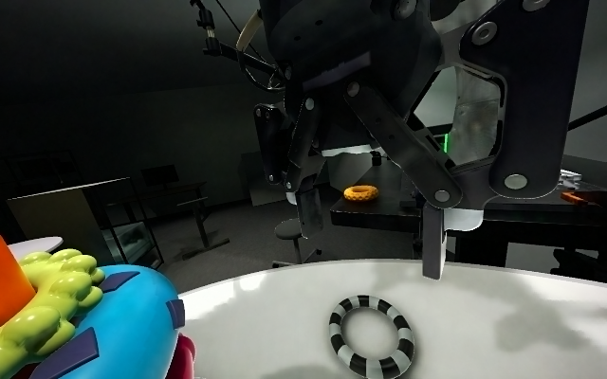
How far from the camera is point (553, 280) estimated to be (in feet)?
0.522

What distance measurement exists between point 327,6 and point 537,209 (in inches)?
17.59

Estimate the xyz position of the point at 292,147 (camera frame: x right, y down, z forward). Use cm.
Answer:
(-0.7, -2.6, 11.4)

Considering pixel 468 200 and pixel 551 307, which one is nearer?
pixel 468 200

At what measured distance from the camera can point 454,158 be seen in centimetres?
41.9

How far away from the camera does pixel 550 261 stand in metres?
1.102

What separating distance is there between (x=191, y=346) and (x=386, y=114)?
0.126 m

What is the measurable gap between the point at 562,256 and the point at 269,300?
459mm

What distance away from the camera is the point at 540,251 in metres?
1.138

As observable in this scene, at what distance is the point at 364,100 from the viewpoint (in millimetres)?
77

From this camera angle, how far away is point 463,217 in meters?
0.074

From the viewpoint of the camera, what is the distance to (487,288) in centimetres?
16.2

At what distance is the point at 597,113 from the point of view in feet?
1.704

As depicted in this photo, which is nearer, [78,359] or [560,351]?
[78,359]

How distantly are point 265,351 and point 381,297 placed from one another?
0.361ft

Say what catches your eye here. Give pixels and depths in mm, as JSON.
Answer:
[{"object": "yellow-green ring", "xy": [65, 283], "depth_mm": 49}, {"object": "yellow ring", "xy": [352, 193], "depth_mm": 466}]

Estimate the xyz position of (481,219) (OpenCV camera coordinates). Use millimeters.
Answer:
(69, 12, 71)

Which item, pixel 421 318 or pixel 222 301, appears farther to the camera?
pixel 222 301
